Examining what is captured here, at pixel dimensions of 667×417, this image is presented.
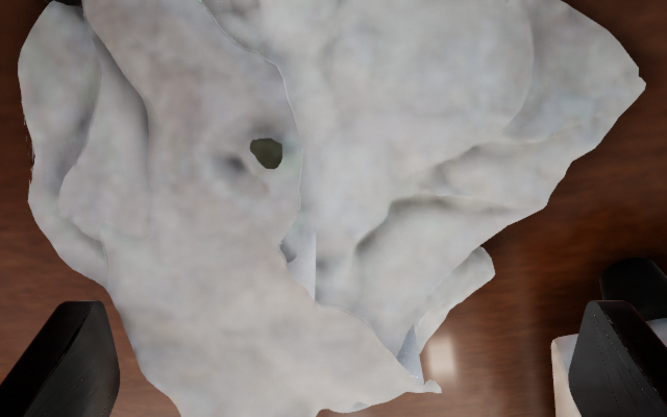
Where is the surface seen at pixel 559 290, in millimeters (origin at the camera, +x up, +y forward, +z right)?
(-25, 168, 69)

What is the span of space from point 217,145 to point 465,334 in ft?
0.475

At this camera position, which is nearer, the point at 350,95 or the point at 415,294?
the point at 350,95

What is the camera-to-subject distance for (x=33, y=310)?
17.0 cm

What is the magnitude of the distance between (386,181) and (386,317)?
0.104 feet

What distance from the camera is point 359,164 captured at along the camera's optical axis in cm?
9.4

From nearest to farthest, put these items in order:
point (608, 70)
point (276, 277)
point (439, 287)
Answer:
1. point (276, 277)
2. point (608, 70)
3. point (439, 287)

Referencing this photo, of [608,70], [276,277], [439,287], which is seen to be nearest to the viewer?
[276,277]

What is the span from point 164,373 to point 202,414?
1.5 cm

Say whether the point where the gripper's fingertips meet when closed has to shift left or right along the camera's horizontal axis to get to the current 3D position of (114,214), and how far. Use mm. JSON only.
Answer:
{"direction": "left", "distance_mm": 35}

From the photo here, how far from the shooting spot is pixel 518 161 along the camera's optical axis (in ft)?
0.338

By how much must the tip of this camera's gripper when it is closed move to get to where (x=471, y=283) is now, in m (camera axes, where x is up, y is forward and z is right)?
(-0.002, 0.031, 0.034)

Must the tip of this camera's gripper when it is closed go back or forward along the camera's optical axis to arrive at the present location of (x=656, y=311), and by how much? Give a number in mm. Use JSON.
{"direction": "forward", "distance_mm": 31}

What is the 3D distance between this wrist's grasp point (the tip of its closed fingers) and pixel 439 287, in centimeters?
3.2

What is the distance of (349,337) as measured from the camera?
99mm

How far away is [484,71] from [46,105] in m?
0.069

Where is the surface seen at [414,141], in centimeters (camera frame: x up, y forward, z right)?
(1.1, 9.3, 1.4)

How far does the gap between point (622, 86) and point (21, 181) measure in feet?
0.437

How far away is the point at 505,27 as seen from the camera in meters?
0.089

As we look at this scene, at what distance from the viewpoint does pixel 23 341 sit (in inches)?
7.24

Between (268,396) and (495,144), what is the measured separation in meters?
0.071

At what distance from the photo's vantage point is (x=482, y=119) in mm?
92

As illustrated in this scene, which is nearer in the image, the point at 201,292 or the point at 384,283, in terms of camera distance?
the point at 201,292

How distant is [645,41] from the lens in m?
0.106

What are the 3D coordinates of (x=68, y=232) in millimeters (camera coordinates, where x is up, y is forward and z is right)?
(-4, 88, -43)

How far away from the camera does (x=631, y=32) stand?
10.5 centimetres

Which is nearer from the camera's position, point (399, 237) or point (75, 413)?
point (75, 413)
